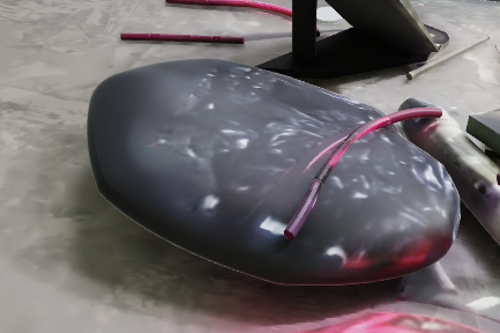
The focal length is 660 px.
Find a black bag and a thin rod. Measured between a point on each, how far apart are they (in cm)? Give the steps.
Black bag: at (210, 156), depth: about 34.2 cm
Thin rod: at (449, 56), depth: about 49.9 cm
Offset in the image plane: about 17.6 cm
Depth offset = 49.9 - 34.2 = 15.7 cm
Straight-line distance = sqrt(offset in the image plane^2 + depth offset^2) = sqrt(17.6^2 + 15.7^2) = 23.6 cm
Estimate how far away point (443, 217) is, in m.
0.326
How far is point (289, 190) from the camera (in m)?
0.327
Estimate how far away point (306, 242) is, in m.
0.308
